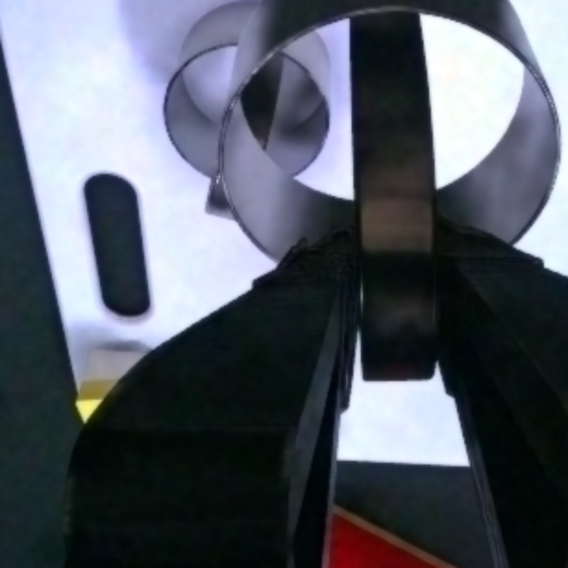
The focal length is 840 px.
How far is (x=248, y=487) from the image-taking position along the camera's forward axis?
0.236 feet

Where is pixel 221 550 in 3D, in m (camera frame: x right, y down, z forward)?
(-0.005, 0.022, 0.073)

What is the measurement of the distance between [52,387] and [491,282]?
36.0 cm

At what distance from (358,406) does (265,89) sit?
21.4cm

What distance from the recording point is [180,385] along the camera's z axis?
3.31 inches

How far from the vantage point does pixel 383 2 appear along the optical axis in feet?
0.46

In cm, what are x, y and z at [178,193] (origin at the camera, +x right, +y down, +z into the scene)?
(-4.2, -3.7, 33.8)

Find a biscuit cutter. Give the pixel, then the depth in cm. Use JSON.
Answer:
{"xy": [387, 21], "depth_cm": 13.7}

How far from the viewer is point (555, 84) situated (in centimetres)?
29.5

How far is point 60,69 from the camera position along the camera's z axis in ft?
0.99

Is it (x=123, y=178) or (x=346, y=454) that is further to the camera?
(x=346, y=454)

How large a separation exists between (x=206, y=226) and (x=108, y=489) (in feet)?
0.92

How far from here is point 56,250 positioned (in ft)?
1.19

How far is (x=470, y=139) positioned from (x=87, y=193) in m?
0.16

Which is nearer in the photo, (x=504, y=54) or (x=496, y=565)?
(x=496, y=565)

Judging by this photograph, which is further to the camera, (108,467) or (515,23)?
(515,23)

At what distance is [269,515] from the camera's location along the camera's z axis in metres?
0.07

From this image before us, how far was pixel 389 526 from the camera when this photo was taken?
19.56 inches
